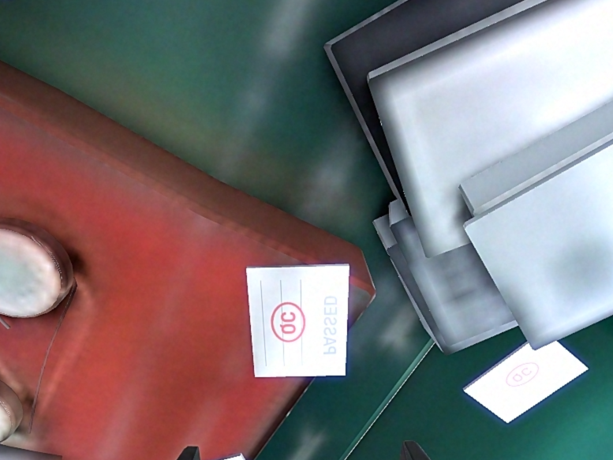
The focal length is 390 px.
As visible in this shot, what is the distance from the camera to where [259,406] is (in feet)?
0.51

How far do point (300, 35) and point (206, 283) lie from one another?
0.09 meters

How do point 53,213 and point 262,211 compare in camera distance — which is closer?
point 53,213

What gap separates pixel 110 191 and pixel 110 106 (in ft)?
0.12

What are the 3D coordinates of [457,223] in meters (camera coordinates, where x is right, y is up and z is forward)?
(0.046, 0.002, 0.122)

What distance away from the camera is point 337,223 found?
0.510ft

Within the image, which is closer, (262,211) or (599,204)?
(599,204)

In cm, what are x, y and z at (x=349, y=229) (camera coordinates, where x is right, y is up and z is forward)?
(1.7, 0.1, 15.7)

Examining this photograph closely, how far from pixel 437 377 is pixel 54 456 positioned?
170mm

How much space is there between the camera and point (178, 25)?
122 millimetres

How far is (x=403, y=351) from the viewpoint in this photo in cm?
18.5

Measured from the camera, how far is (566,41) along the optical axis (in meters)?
0.10

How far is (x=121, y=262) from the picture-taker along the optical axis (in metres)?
0.12

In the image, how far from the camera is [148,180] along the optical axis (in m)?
0.12

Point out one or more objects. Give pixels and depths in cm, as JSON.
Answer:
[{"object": "pale rectangular slab", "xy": [609, 252], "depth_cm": 11.9}, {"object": "small white rectangle", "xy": [536, 375], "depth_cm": 19.1}]

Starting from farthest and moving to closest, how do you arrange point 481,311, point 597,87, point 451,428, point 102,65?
point 451,428, point 481,311, point 102,65, point 597,87

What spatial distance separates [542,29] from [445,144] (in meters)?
0.04

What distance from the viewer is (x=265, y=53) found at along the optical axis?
127mm
